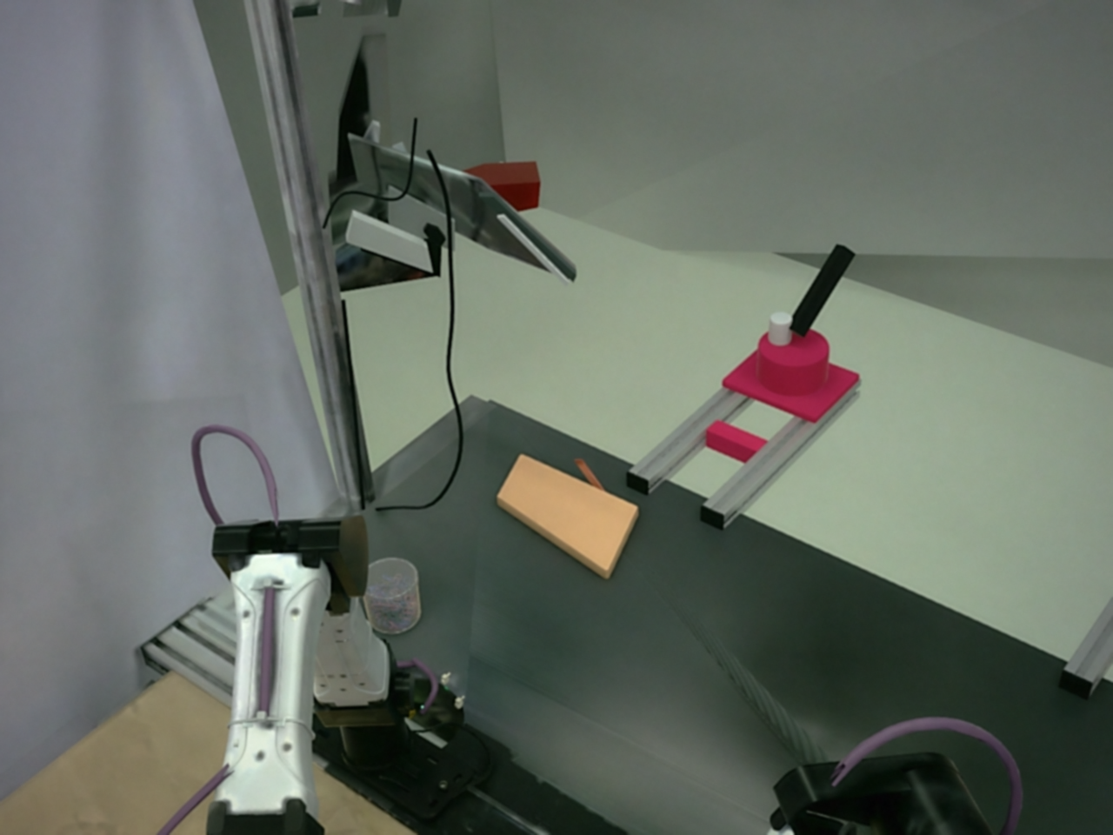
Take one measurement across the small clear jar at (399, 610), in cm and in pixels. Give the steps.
Real size ≈ 5.5 cm
Edge pixels: (368, 617), (419, 607)
Size in the image = √((419 − 368)² + (617 − 607)²) = 52 px
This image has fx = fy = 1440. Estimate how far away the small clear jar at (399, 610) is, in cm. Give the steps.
Depth = focal length × real size / size in the image = 1440 × 5.5 / 52 = 152.3 cm
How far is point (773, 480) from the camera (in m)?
1.695
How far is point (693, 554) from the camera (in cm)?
159.9
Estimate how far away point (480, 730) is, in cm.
141.8
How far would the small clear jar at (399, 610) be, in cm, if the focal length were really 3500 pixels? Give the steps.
Depth = focal length × real size / size in the image = 3500 × 5.5 / 52 = 370.2 cm
